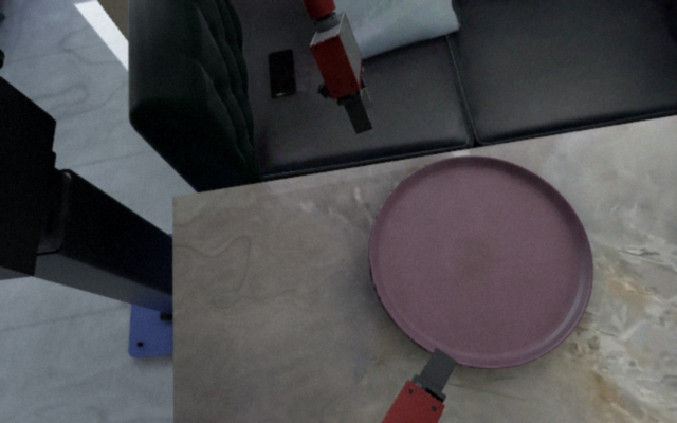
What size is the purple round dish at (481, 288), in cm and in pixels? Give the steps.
Actual size: about 35.3 cm
Edges: (400, 181), (561, 342)
Size in the image = sqrt((561 - 400)^2 + (342 - 181)^2) = 228 px
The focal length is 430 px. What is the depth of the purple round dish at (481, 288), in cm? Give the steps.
Distance = focal length * actual size / size in the image = 430 * 35.3 / 228 = 66.6 cm
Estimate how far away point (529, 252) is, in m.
0.707
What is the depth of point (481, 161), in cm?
75.8
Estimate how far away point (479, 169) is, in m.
0.764
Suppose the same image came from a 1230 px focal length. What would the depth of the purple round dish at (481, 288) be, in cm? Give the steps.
Distance = focal length * actual size / size in the image = 1230 * 35.3 / 228 = 190.4 cm
